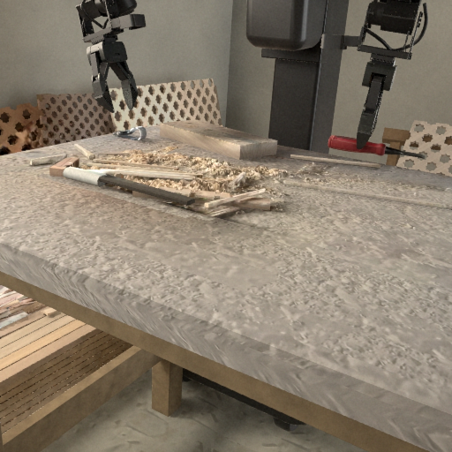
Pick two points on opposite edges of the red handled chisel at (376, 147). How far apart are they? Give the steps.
Real size: about 19.1 cm
Opposite edges: (328, 141), (422, 154)
Size in pixels = sqrt((422 - 328)^2 + (154 - 141)^2) = 95 px
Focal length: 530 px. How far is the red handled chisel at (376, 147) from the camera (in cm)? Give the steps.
Distance from the camera = focal length * real size / size in pixels = 530 * 19.1 / 95 = 106.6 cm
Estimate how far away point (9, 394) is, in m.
1.48
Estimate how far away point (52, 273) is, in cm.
65.9
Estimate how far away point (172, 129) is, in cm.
133.9
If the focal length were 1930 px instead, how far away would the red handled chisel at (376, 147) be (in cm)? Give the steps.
Distance from the camera = focal length * real size / size in pixels = 1930 * 19.1 / 95 = 388.0 cm
